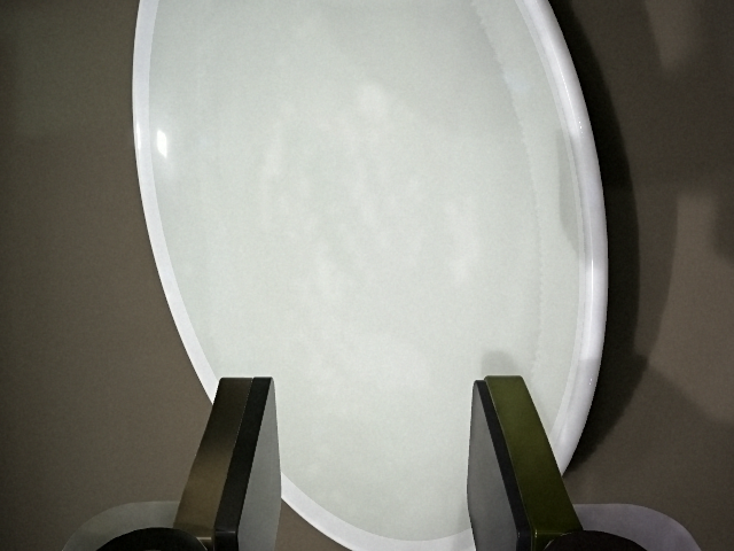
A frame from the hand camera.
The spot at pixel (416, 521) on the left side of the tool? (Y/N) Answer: N
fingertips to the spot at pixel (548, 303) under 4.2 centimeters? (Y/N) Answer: N
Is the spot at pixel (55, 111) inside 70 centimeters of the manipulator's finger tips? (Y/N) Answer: Y
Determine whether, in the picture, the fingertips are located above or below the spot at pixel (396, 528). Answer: The fingertips appear above the spot at pixel (396, 528) in the picture.
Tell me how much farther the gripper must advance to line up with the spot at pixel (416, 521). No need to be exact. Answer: It's 9 centimeters.
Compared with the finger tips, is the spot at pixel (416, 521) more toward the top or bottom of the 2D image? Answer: The spot at pixel (416, 521) is closer to the bottom edge than the finger tips.
